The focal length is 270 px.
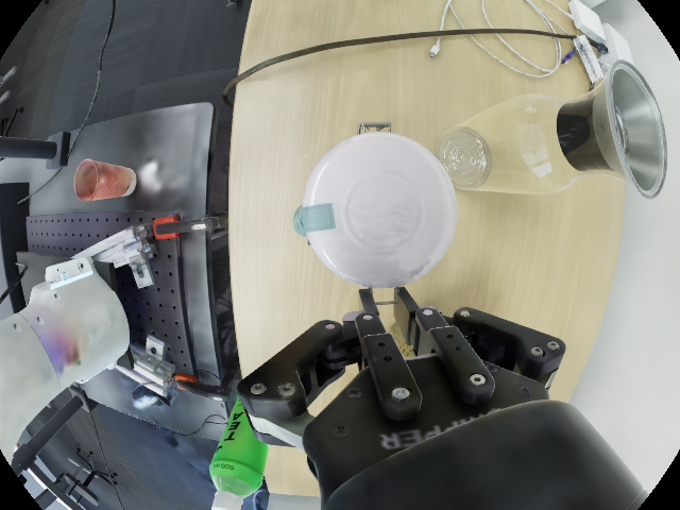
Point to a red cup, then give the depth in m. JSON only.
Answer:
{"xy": [90, 173], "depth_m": 0.243}

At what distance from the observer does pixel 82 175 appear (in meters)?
0.229

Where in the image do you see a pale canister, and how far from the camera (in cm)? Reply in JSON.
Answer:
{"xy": [355, 217], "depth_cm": 15.0}

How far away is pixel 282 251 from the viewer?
1.079 ft

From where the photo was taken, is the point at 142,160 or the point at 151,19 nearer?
the point at 142,160

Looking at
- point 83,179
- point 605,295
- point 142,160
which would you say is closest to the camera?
point 83,179

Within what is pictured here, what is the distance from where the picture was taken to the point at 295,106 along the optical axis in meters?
0.293

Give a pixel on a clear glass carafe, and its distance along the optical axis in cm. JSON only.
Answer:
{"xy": [533, 129], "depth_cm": 14.0}

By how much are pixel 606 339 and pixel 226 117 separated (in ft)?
4.932

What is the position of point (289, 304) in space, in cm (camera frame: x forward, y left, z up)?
(34.3, 6.6, -6.4)

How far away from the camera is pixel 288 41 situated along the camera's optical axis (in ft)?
0.891

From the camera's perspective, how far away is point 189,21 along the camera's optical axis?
83.4cm

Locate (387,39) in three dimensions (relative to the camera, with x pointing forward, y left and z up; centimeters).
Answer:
(26.0, -5.9, 27.0)

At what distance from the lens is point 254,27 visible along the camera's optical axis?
0.263m

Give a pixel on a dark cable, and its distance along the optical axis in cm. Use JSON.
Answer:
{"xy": [430, 34], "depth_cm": 26.1}

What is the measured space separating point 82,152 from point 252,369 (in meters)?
0.475

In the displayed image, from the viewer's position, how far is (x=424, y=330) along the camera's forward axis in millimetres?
112

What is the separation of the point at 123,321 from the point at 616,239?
88.3cm

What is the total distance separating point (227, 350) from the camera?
0.456 m

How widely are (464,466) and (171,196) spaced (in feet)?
1.322

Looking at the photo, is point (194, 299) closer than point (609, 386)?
Yes
